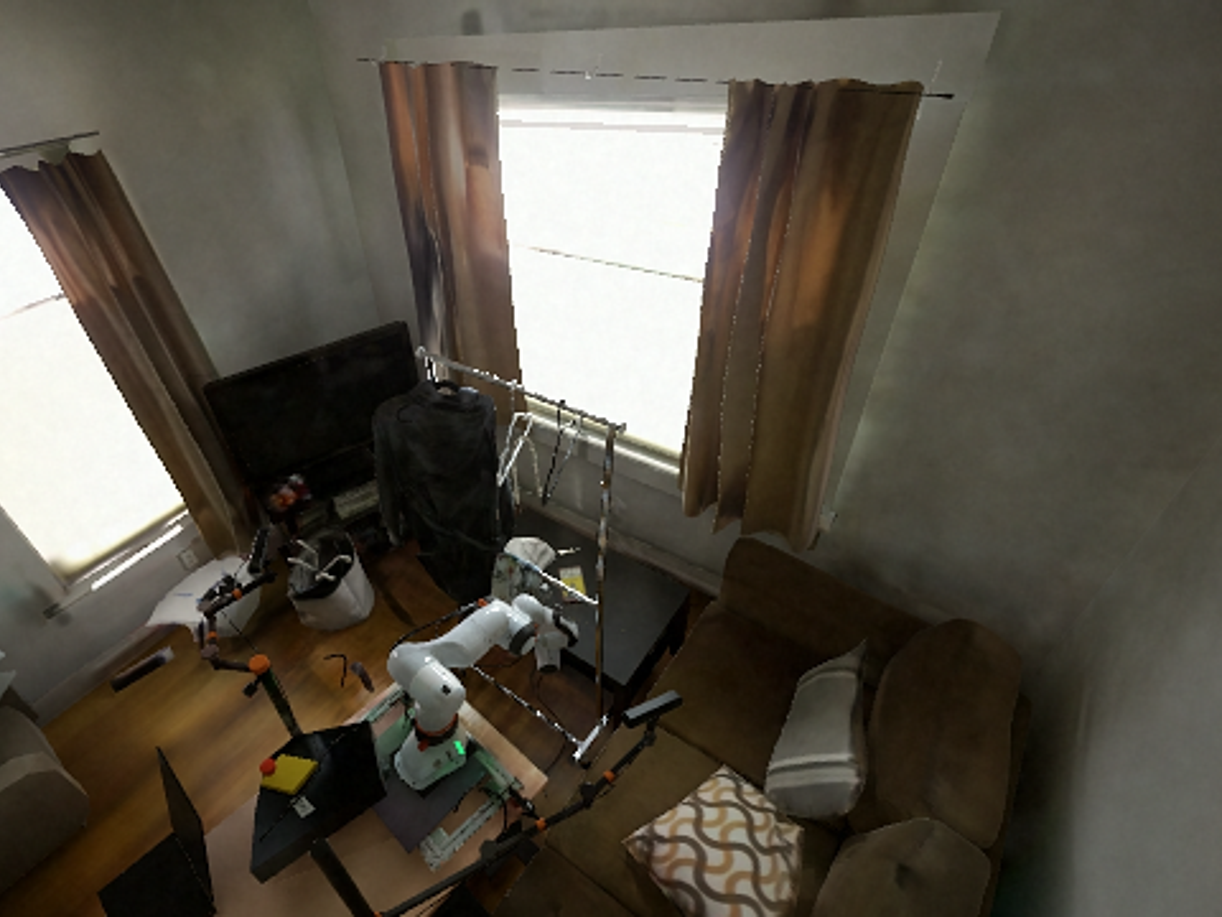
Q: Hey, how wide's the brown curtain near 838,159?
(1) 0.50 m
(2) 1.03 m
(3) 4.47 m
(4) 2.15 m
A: (1)
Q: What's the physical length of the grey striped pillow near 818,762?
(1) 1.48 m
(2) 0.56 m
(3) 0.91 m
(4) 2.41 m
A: (2)
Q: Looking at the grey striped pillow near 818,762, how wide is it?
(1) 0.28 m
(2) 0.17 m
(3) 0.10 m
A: (1)
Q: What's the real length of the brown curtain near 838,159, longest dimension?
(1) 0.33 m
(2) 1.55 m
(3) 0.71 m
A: (2)
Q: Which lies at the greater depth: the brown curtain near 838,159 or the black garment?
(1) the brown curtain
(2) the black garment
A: (2)
